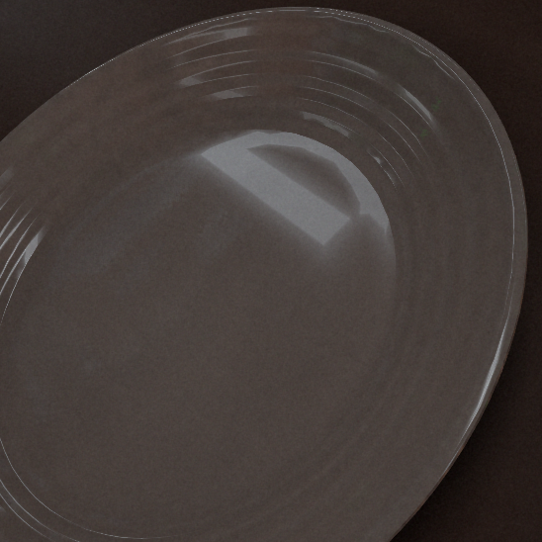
Judging by eye, the spot at pixel <51, 448> is 0.167 meters from the camera.
In this image, the depth of the spot at pixel <360, 204> is roughly 0.170 meters.
Of the spot at pixel <264, 181> and the spot at pixel <496, 188>, the more distant from the viewpoint is the spot at pixel <264, 181>.
The spot at pixel <106, 323> is at a depth of 0.184 meters.
From where the picture was taken, the spot at pixel <138, 345> is about 0.174 meters away.
From the lens, the spot at pixel <62, 424> is about 0.170 meters away.
Measured point to point, the spot at pixel <106, 323> and the spot at pixel <264, 181> are 0.069 meters apart.
